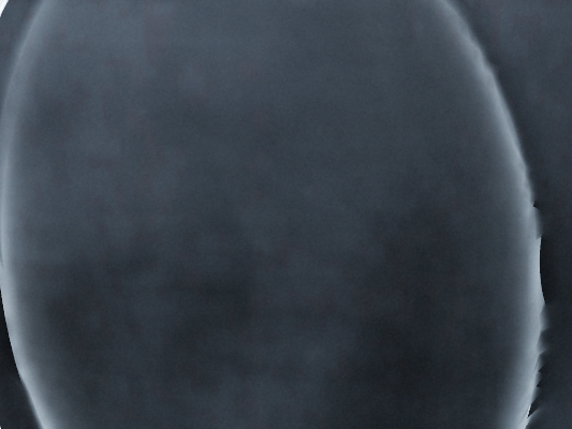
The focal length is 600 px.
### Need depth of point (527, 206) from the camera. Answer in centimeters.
Roughly 8.2 centimeters from the viewpoint.

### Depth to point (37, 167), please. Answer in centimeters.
7.2 centimeters or so.

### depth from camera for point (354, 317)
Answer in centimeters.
Point (354, 317) sits about 7.1 centimeters away.

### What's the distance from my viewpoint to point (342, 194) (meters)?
I'd say 0.068 meters.

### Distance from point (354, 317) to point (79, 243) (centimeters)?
My estimate is 3.4 centimeters.

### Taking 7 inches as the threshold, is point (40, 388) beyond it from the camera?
No.

